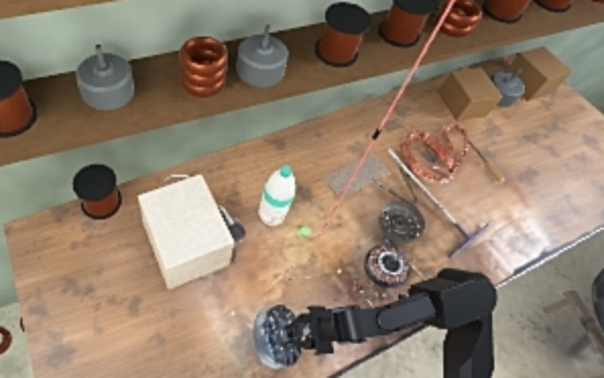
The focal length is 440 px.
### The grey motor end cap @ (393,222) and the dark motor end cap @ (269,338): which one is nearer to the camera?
the dark motor end cap

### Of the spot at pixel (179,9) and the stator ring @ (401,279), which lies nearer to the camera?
the spot at pixel (179,9)

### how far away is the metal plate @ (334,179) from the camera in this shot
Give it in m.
1.60 m

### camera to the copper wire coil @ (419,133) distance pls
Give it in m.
1.77 m

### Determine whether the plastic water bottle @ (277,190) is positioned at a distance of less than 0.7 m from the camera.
no

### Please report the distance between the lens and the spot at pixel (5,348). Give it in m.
1.97 m

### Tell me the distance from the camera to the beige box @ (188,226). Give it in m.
1.21 m

